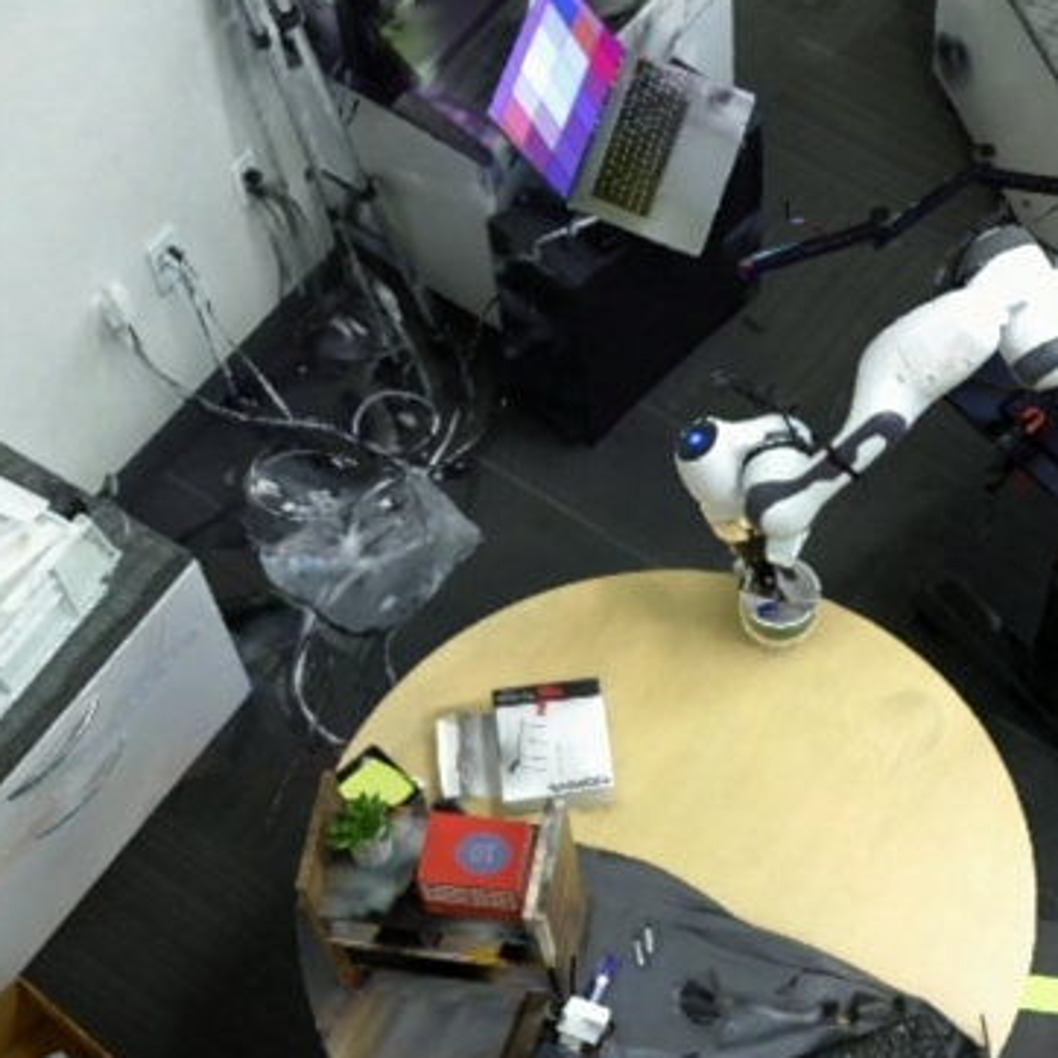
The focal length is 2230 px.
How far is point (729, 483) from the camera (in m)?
3.04
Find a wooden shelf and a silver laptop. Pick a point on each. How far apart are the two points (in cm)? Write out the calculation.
Wooden shelf: at (393, 907), depth ≈ 289.3 cm
Silver laptop: at (553, 100), depth ≈ 388.9 cm
Gap in the image plane ≈ 135.1 cm
Depth gap = 388.9 − 289.3 = 99.6 cm
Total distance = √(gap in the image plane² + depth gap²) = √(135.1² + 99.6²) = 167.8 cm
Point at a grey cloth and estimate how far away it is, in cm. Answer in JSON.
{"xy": [767, 974], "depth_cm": 313.6}
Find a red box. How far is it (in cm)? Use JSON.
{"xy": [466, 878], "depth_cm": 279.6}
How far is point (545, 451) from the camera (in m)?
4.38
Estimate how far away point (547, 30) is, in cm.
389.1
